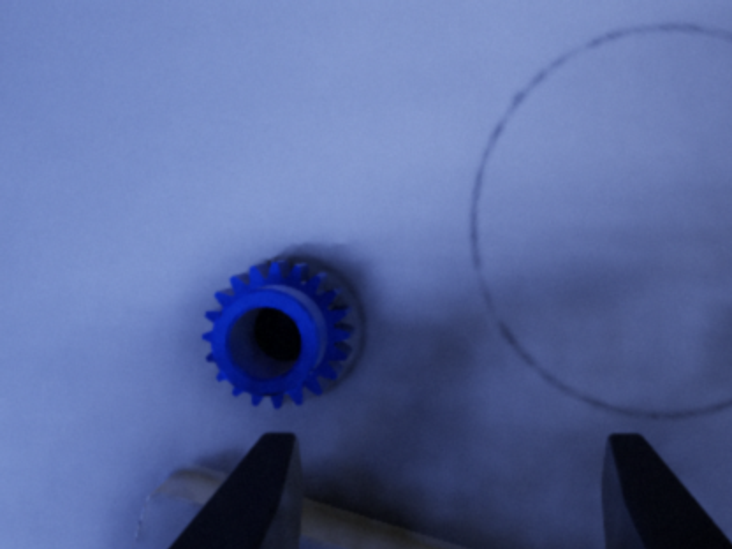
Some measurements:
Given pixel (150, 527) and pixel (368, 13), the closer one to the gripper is pixel (150, 527).
